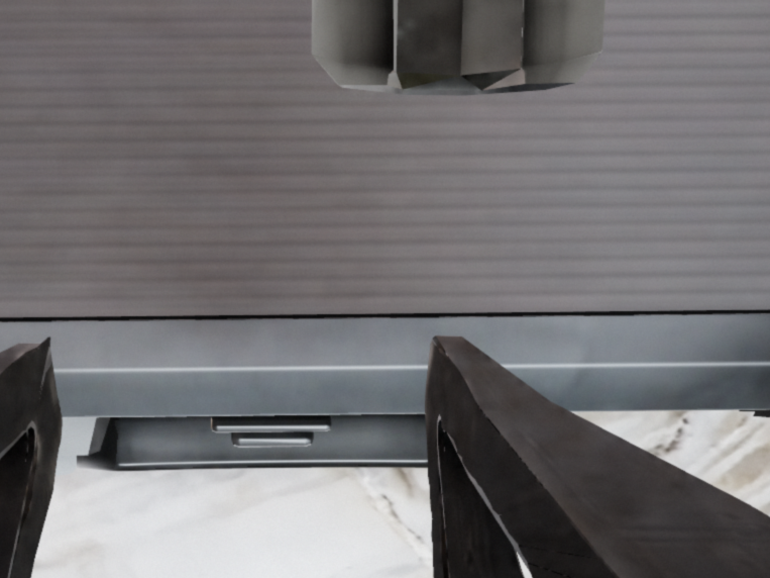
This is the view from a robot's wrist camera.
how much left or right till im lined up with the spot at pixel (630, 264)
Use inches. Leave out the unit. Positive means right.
+3.4
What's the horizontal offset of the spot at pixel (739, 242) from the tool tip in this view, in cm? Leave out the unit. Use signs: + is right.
+11.2
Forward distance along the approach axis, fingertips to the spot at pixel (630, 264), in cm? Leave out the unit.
8.1
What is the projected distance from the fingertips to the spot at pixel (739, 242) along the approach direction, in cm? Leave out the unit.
8.4
